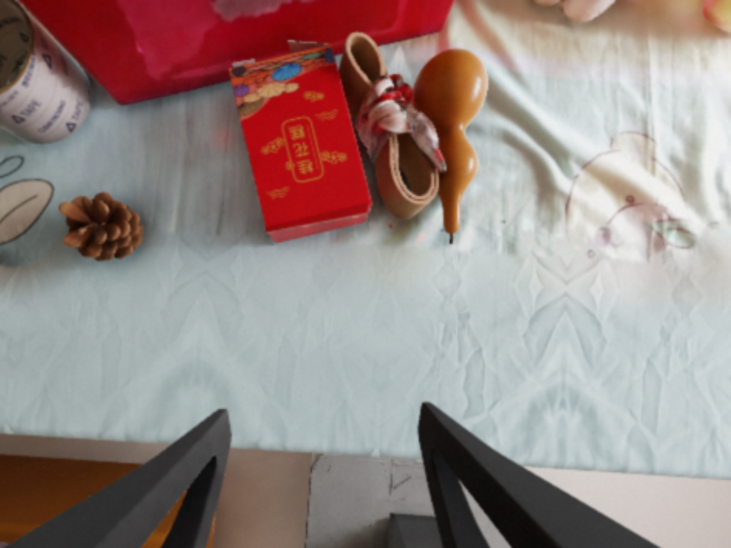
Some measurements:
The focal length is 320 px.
Q: What's the camera depth reading for the small red printed box near <303, 145>? (Unit: cm)
A: 22.5 centimeters
Q: If I'm looking through this camera, how far away is the orange gourd near <450, 96>? (Unit: cm)
A: 23.8 centimeters
Q: So how far away from us is the beige folded strap near <396, 131> in this picture? (Unit: cm)
A: 22.9 centimeters
Q: Checking: how far is the brown pine cone near <105, 227> from my camera right now? (Unit: cm)
A: 21.1 centimeters
Q: Is pixel <172, 485> nearer to the point the photo was taken from than pixel <294, 219>?
A: yes
Q: What depth does the camera see the white tape roll near <34, 102> at? (Unit: cm)
A: 20.8 centimeters
Q: distance camera pixel <441, 56>
(Unit: cm)
A: 24.1 centimeters
